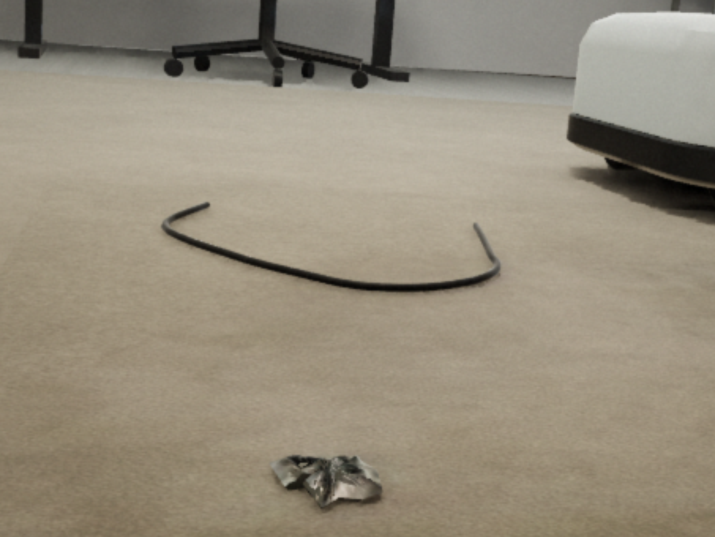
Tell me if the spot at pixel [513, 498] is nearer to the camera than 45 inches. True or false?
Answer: true
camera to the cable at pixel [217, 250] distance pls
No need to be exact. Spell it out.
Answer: forty-four inches
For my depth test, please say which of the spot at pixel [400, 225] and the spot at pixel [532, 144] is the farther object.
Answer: the spot at pixel [532, 144]
